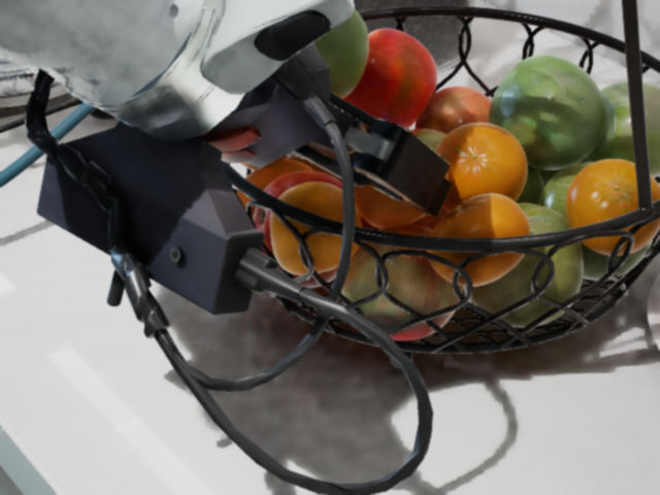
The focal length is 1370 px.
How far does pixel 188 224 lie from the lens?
1.949 feet

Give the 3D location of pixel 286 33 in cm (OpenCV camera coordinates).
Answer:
(-1.8, -9.0, 57.7)

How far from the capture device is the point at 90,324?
820 mm

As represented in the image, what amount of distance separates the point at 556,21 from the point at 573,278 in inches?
9.41

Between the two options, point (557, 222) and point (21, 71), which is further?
point (21, 71)

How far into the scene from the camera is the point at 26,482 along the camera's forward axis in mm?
740

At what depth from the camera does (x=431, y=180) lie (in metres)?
0.683

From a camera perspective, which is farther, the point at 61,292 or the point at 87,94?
the point at 61,292

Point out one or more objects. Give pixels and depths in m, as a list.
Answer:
- green apple (529, 101): 0.803 m

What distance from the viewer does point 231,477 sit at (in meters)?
0.706

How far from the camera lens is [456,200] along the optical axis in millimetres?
775

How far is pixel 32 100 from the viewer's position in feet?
2.179

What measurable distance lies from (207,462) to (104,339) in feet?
0.418

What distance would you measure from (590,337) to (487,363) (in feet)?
0.219

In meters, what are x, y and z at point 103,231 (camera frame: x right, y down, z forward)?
(-0.105, -0.007, 0.633)

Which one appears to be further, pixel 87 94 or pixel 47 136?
pixel 47 136

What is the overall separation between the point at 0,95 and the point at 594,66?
467 millimetres

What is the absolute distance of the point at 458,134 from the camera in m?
0.780
